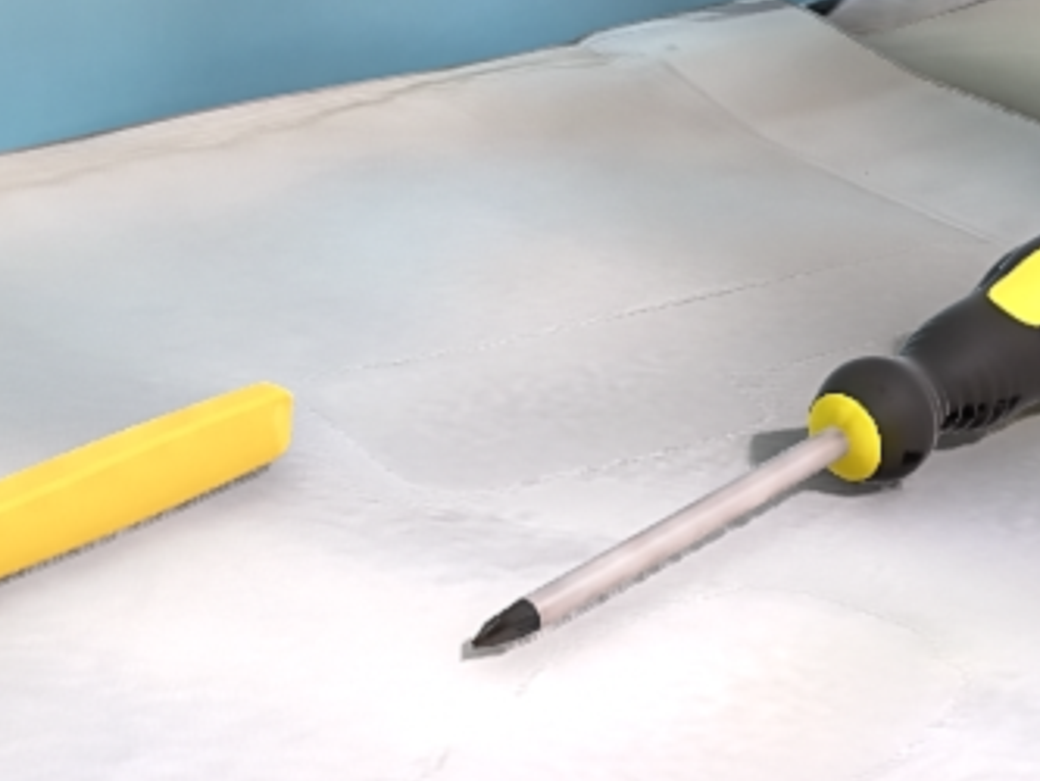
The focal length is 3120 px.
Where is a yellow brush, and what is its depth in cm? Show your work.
Position in the image: (26, 532)
Edge pixels: (107, 437), (140, 521)
Apparent size = sqrt((140 - 107)**2 + (521 - 437)**2) = 90 px
Actual size ~ 1.6 cm
Depth = focal length * actual size / apparent size = 3120 * 1.6 / 90 = 55.5 cm
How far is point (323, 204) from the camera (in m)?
0.69
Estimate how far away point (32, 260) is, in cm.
64.0
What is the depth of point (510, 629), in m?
0.52
